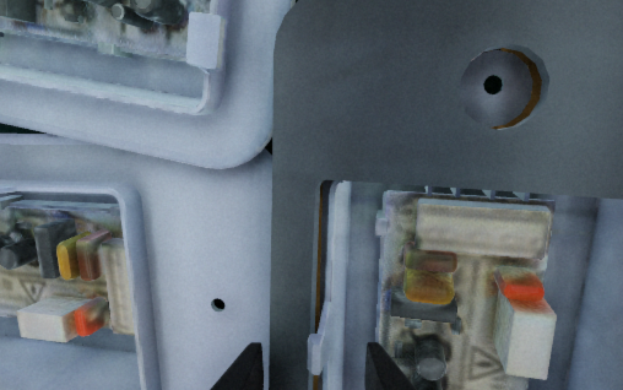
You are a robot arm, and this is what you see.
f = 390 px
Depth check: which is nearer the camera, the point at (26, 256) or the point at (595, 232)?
point at (595, 232)

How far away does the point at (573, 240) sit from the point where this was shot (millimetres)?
113

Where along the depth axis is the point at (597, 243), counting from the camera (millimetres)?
108

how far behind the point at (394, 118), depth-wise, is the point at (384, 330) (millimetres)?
40

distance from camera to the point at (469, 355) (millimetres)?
119

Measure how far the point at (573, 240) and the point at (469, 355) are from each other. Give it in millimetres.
46

